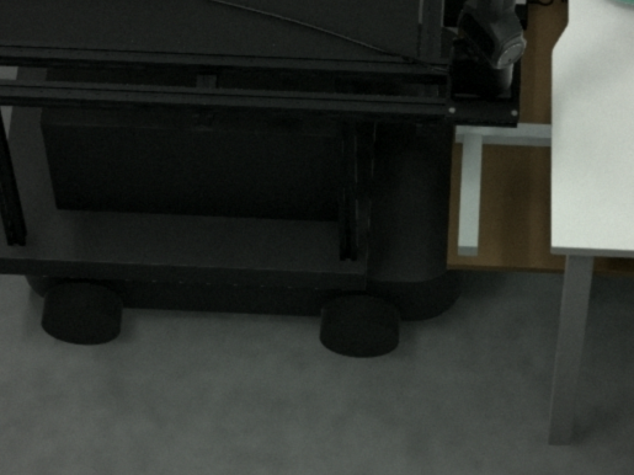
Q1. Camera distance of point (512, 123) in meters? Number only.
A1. 4.40

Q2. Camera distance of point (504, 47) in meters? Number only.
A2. 4.23

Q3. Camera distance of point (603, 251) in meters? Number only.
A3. 4.40

